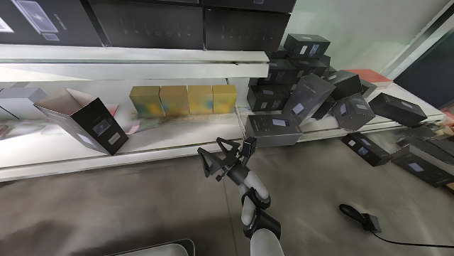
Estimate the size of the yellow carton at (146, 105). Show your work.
Real size ≈ 11.9 cm
Edge pixels: (146, 86), (147, 117)
Size in pixels = √((147 - 146)² + (117 - 86)²) = 31 px
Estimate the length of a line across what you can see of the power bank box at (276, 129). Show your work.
Real size ≈ 19.5 cm
Edge pixels: (245, 132), (299, 128)
Size in pixels = √((299 - 245)² + (132 - 128)²) = 54 px
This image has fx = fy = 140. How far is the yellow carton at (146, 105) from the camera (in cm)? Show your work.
Depth = focal length × real size / size in pixels = 140 × 11.9 / 31 = 53.7 cm
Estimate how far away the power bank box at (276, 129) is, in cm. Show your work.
Depth = focal length × real size / size in pixels = 140 × 19.5 / 54 = 50.6 cm
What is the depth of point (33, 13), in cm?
21.7
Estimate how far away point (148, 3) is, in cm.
23.3
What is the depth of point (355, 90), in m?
0.563
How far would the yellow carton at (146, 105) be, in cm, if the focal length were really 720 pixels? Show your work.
Depth = focal length × real size / size in pixels = 720 × 11.9 / 31 = 276.4 cm
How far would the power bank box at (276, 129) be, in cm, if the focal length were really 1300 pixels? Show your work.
Depth = focal length × real size / size in pixels = 1300 × 19.5 / 54 = 469.4 cm
